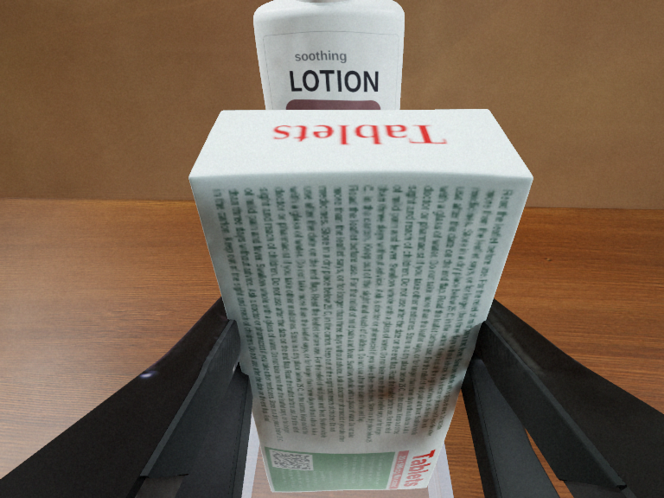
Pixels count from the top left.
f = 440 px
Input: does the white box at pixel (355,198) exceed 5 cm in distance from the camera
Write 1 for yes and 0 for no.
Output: 1
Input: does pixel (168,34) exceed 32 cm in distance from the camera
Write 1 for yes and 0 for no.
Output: 1
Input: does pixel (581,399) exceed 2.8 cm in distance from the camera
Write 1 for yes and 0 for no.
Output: 1
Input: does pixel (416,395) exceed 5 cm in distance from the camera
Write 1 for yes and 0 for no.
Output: 1
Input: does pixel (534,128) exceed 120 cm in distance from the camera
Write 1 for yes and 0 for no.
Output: 0
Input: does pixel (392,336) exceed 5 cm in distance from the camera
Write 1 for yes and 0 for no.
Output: 1
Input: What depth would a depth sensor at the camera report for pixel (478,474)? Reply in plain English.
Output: Its depth is about 30.8 cm.
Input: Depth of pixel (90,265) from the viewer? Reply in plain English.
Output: I'd estimate 50.5 cm.
